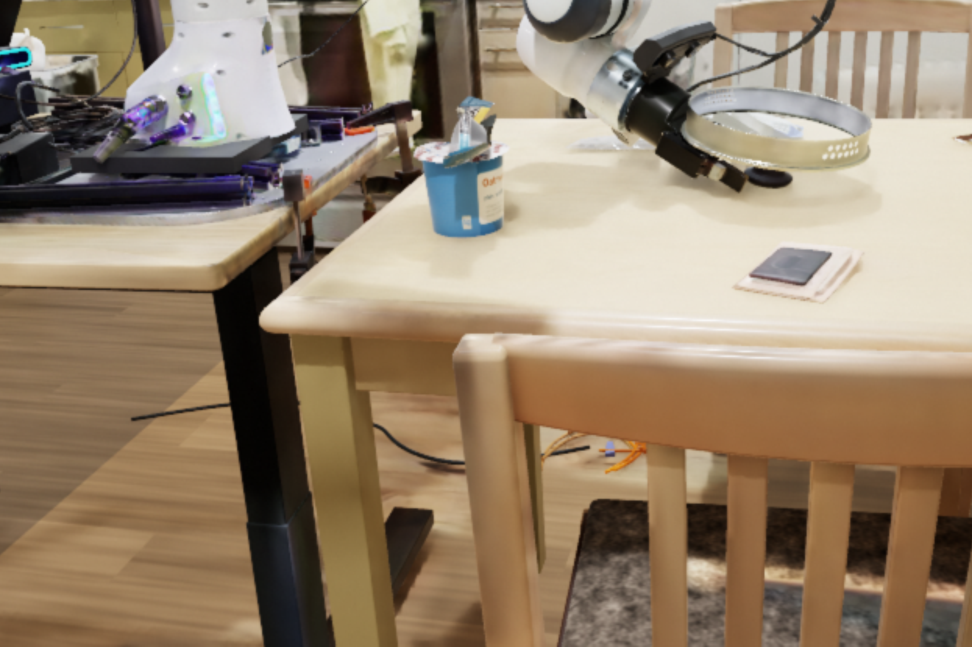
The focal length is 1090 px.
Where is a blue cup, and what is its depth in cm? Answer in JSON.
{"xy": [459, 189], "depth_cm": 108.3}
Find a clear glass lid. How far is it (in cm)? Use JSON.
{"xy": [835, 136], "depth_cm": 124.5}
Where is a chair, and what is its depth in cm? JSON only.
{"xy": [872, 568], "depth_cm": 106.5}
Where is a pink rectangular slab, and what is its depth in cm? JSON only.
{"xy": [808, 272], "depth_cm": 92.6}
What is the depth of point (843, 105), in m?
1.24
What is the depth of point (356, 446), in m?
1.02
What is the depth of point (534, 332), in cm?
90.4
